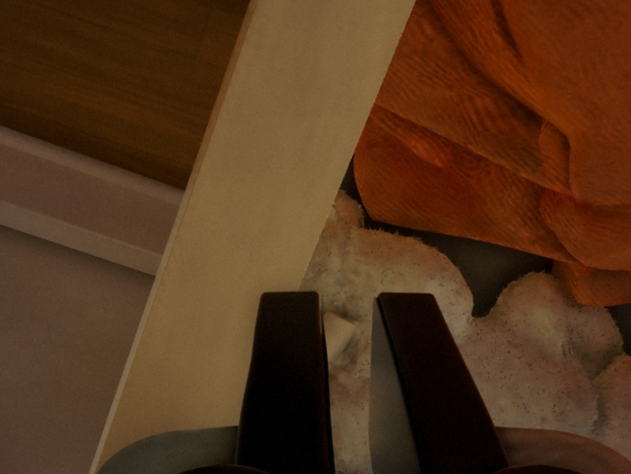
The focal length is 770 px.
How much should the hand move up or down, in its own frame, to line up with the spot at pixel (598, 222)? Down by 1.1 in
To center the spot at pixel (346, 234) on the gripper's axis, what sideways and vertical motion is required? Right by 0.5 in, down by 1.8 in
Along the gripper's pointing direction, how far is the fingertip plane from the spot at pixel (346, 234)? 7.2 in
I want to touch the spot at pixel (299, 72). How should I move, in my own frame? Left by 0.2 in, up by 1.3 in, forward by 1.3 in
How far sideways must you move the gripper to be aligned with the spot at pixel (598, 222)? Right by 3.5 in
